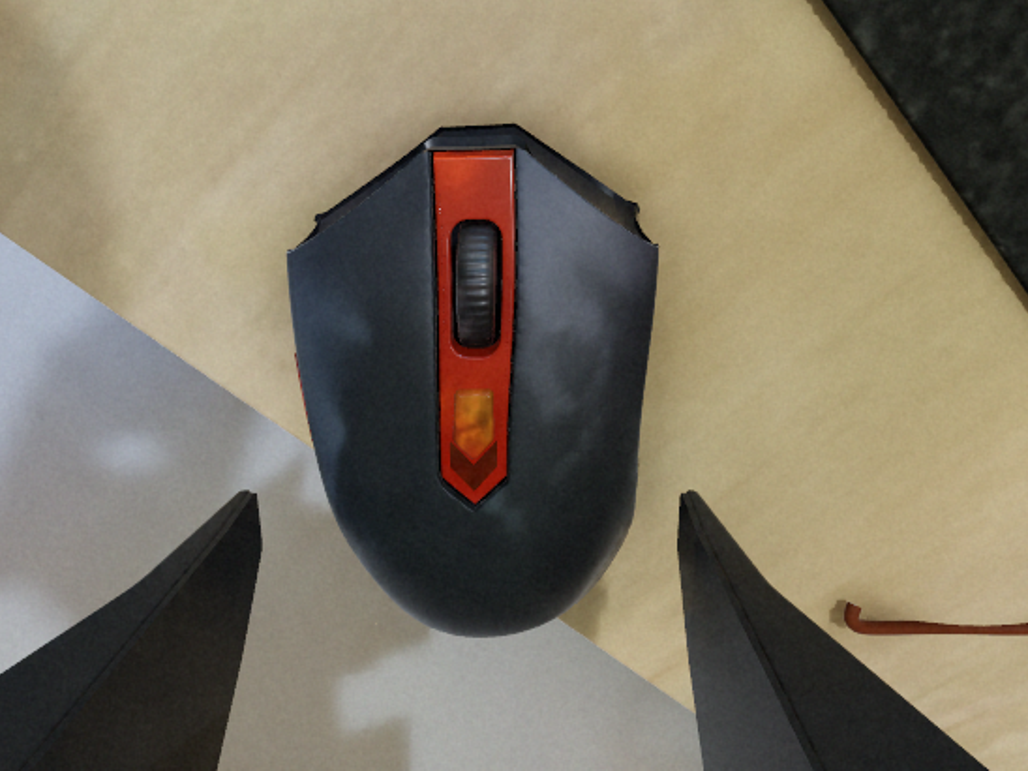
Operator: real length of the black computer mouse at (417, 287)?
Robot: 95 millimetres.
Operator: is the black computer mouse at (417, 287) over 100 millimetres wide
Answer yes or no.
Robot: No.
Operator: please estimate depth for the black computer mouse at (417, 287)
Robot: 127 millimetres.
